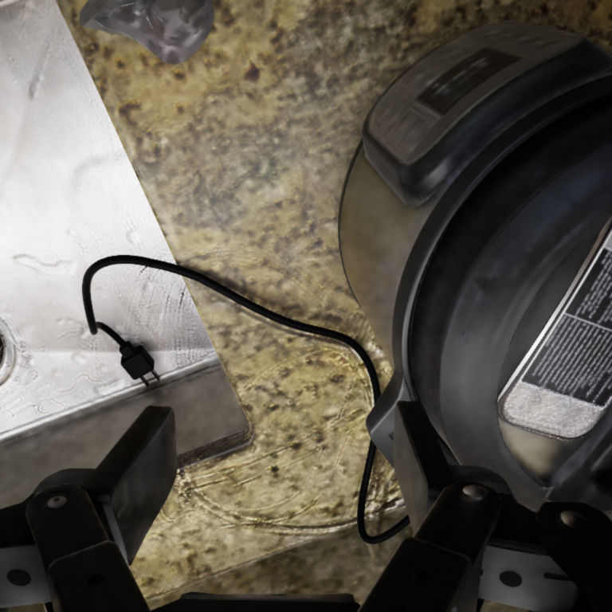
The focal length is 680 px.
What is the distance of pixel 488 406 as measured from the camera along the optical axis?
30.2 cm

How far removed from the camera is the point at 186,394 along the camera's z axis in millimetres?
680

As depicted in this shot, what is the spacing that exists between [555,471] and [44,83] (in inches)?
19.19

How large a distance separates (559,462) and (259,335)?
265 millimetres

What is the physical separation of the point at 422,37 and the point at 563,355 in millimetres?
255

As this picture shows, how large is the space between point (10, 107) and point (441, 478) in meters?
0.542

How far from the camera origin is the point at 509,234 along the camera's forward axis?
27.5 centimetres

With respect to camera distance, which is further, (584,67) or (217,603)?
(584,67)

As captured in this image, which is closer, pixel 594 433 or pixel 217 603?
pixel 217 603

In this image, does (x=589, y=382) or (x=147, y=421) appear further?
(x=589, y=382)

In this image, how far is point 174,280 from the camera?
663 millimetres

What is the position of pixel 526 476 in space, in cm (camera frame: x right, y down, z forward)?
(10.5, 8.2, 32.5)

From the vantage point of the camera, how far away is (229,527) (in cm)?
62.2

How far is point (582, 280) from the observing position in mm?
280

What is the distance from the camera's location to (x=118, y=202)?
61.9cm

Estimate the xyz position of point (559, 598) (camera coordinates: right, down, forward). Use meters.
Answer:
(0.050, 0.057, 0.133)

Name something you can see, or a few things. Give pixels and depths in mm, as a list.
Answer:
- black power cord (131, 357): 675 mm

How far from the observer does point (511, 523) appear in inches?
5.42
